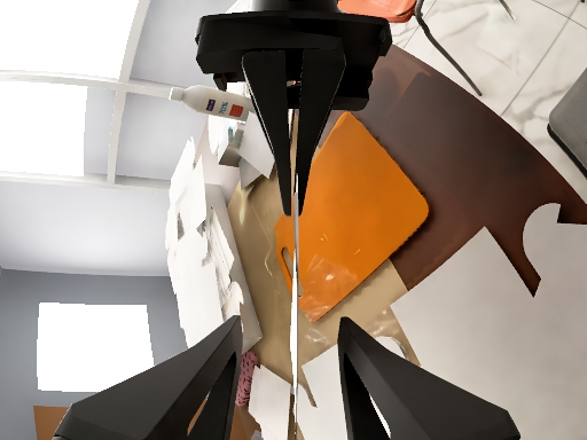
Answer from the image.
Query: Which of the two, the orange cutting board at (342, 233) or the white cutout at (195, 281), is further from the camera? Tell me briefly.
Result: The white cutout, by depth.
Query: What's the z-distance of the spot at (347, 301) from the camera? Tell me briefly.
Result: I'd estimate 31.3 cm.
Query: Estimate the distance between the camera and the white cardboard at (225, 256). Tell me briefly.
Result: 41.4 cm from the camera.
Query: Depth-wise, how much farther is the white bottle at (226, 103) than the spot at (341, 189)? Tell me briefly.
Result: Roughly 17.7 cm farther from the camera.
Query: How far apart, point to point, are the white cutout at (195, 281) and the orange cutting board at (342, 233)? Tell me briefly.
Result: The distance is about 32.2 cm.
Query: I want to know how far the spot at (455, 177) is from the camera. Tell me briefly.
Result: Close to 21.4 cm.
